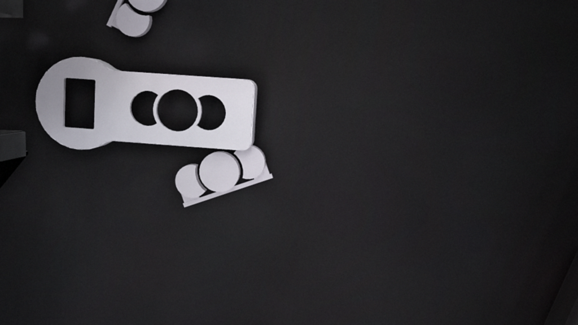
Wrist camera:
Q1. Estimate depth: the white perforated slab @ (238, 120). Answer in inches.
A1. Its depth is about 6.6 in.

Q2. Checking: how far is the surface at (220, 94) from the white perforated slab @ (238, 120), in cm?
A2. ~0.8 cm

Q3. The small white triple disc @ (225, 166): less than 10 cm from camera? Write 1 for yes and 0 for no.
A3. 0

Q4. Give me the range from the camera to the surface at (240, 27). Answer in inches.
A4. About 6.8 in from the camera.

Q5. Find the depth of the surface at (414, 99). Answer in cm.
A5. I'd say 17.1 cm.

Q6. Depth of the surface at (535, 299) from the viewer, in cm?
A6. Looks like 17.5 cm.

